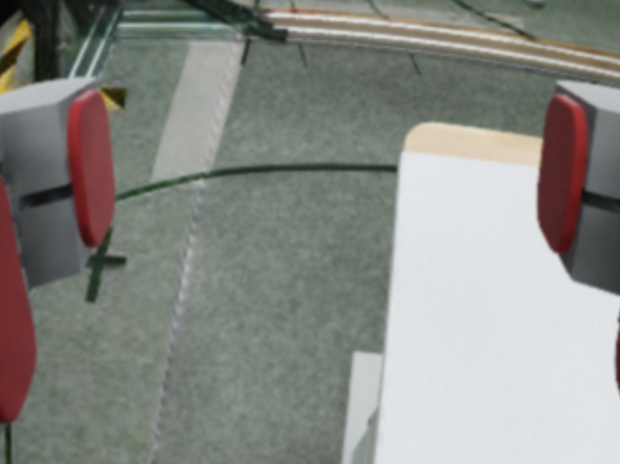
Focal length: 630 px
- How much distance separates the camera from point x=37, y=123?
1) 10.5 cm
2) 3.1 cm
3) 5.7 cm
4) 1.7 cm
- 1
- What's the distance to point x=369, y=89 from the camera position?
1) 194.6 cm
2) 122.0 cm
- 2
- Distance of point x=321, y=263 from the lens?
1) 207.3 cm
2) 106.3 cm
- 2
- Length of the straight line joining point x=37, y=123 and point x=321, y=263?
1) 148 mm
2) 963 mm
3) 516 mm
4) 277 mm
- 2
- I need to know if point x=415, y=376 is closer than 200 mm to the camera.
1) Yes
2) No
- 2
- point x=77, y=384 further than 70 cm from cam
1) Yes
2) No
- 1
